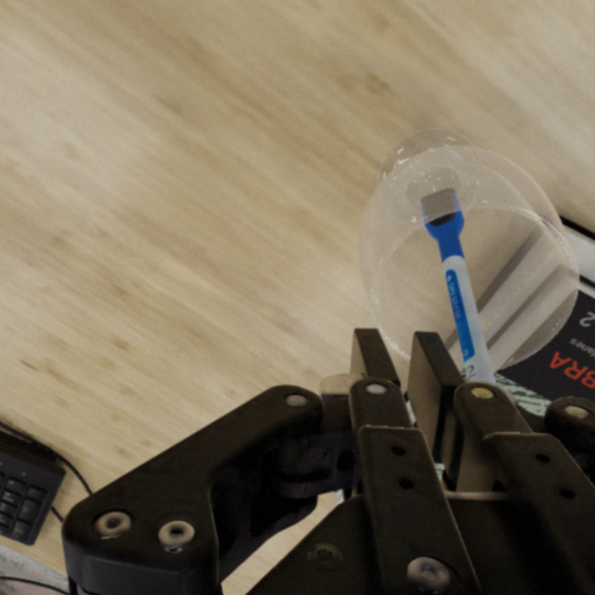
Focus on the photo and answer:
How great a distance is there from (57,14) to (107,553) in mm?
315

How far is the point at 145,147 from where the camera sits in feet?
1.119

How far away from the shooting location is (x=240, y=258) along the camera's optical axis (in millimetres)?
375

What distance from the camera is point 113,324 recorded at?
41.1cm

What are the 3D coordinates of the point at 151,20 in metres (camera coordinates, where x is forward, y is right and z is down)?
(0.305, -0.079, -0.150)

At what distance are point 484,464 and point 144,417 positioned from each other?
0.390 metres

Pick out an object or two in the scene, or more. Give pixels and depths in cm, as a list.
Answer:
- blue marker (473, 363): 22.9 cm
- black keyboard (0, 463): 46.9 cm

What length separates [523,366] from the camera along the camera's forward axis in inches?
12.88

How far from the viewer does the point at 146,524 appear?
0.083 metres

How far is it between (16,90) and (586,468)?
345 millimetres

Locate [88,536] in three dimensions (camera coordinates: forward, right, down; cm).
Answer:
(8.1, -3.0, 3.4)

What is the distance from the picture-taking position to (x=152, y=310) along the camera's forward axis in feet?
1.319

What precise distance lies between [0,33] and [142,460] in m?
0.335

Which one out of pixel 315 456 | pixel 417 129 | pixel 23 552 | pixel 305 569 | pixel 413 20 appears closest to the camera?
pixel 305 569

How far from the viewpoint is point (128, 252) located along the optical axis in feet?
1.244

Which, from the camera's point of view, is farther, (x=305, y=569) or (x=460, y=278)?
(x=460, y=278)

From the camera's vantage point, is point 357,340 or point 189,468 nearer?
point 189,468

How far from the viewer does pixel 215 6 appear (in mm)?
299
